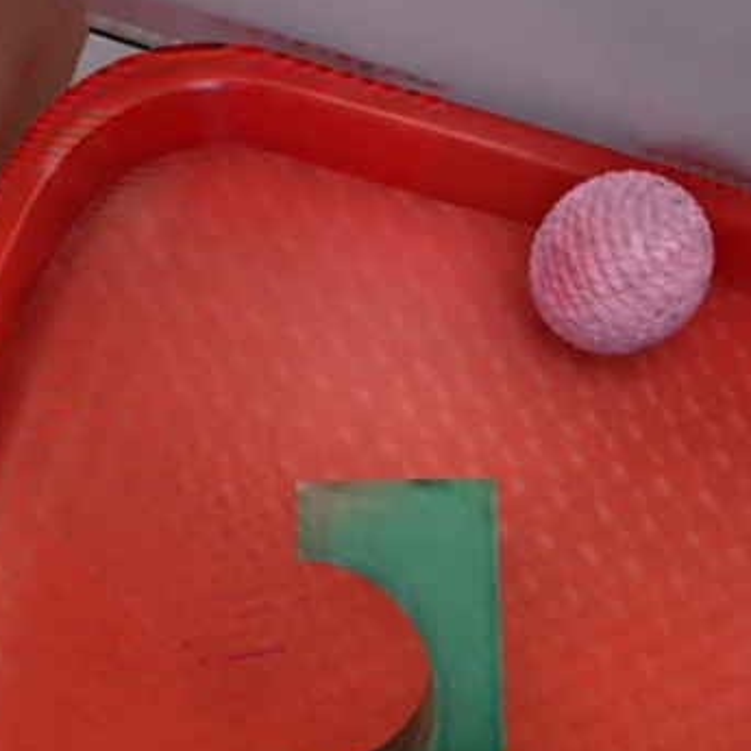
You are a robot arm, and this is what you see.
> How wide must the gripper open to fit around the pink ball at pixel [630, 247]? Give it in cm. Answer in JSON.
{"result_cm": 3.9}
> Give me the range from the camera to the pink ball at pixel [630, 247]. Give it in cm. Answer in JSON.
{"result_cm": 12.7}
